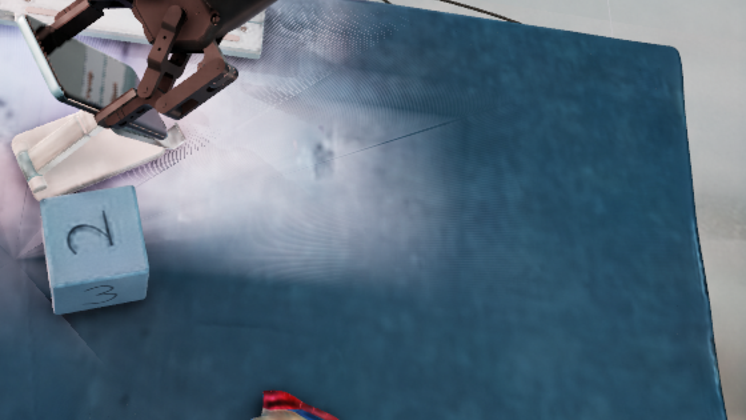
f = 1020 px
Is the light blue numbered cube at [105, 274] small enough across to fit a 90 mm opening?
Yep
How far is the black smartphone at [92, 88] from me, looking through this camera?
738 mm
